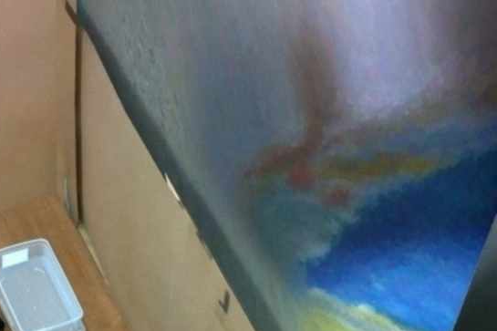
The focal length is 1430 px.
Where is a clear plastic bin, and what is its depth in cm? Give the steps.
Location: (56, 318)
Opposite edges: (5, 307), (66, 278)
Apparent size = sqrt((66 - 5)^2 + (307 - 278)^2) = 68 px
Real size: about 19.1 cm
Depth = focal length * real size / apparent size = 1430 * 19.1 / 68 = 401.7 cm
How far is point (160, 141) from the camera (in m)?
3.592
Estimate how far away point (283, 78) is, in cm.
281.6
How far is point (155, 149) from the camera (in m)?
3.650
